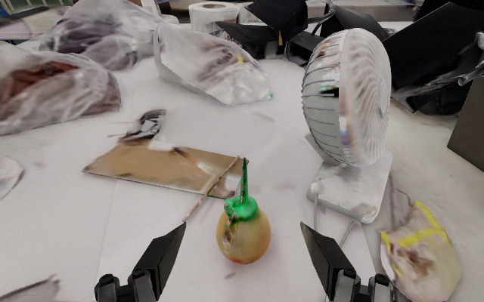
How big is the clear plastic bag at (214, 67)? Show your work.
True size ≈ 33.4 cm
Edges: (153, 46), (272, 88)
Apparent size = √((272 − 153)² + (88 − 46)²) = 126 px
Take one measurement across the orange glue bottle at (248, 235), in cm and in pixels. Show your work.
True size ≈ 5.8 cm
Edges: (216, 240), (271, 232)
Apparent size = √((271 − 216)² + (240 − 232)²) = 56 px
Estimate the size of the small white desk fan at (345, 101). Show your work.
True size ≈ 22.2 cm
Edges: (344, 30), (349, 217)
Apparent size = √((349 − 344)² + (217 − 30)²) = 187 px
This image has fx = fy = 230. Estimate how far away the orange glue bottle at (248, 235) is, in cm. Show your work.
Depth = focal length × true size / apparent size = 230 × 5.8 / 56 = 23.8 cm
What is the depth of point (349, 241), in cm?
27.4
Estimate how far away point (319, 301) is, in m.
0.227
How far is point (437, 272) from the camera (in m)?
0.243
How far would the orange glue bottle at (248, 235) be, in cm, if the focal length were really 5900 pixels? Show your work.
Depth = focal length × true size / apparent size = 5900 × 5.8 / 56 = 611.1 cm
